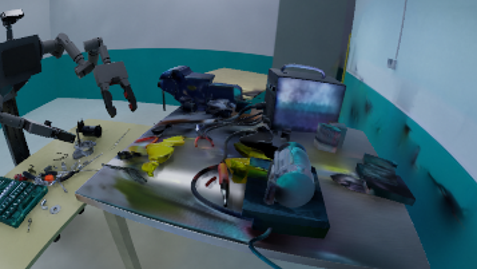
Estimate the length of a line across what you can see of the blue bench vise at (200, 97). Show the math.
Physical span ≈ 24.5 cm
Edges: (200, 73), (200, 111)
Span in pixels = 111 − 73 = 38 px
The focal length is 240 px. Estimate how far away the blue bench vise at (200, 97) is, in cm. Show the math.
Depth = focal length × physical span / span in pixels = 240 × 24.5 / 38 = 154.7 cm
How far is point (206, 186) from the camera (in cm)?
88.9
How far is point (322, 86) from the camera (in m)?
1.167
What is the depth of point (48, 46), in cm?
111.8
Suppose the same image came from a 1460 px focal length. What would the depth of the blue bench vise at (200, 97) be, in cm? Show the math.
Depth = focal length × physical span / span in pixels = 1460 × 24.5 / 38 = 941.3 cm
